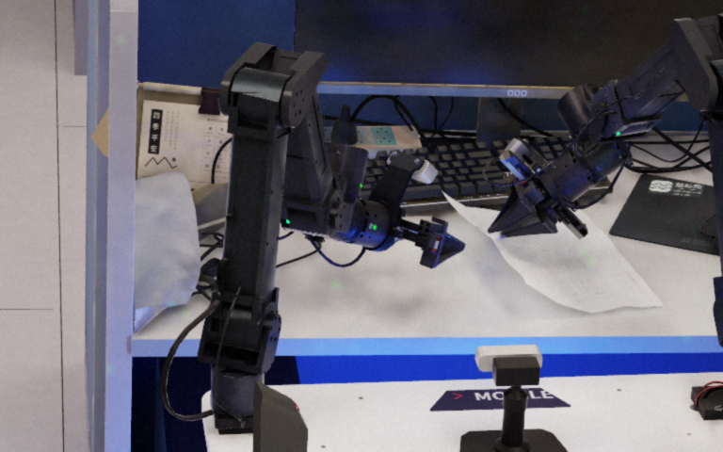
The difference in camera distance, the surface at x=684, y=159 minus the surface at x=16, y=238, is -1.28 meters.
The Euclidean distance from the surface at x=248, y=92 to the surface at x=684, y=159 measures 1.03 meters.
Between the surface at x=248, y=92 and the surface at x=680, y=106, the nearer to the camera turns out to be the surface at x=248, y=92.
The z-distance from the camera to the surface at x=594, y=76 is 3.59 meters.
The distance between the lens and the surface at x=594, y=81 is 3.60 meters.
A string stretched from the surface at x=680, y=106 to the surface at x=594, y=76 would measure 0.26 meters.
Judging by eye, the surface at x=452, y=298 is 3.34 meters from the camera.
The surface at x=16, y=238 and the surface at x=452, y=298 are 1.86 meters apart.
